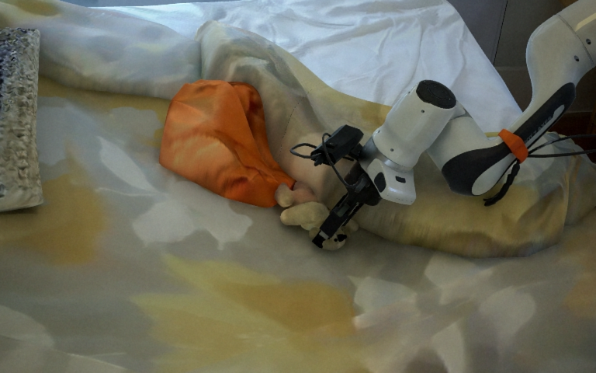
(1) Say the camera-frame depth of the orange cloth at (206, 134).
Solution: Roughly 2.28 m.
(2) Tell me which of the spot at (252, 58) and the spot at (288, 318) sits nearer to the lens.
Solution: The spot at (288, 318) is in front.
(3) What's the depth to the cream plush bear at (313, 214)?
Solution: Somewhere near 2.24 m.
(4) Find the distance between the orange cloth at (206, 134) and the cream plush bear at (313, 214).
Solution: Roughly 0.24 m in a straight line.
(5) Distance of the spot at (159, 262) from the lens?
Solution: 2.14 m.
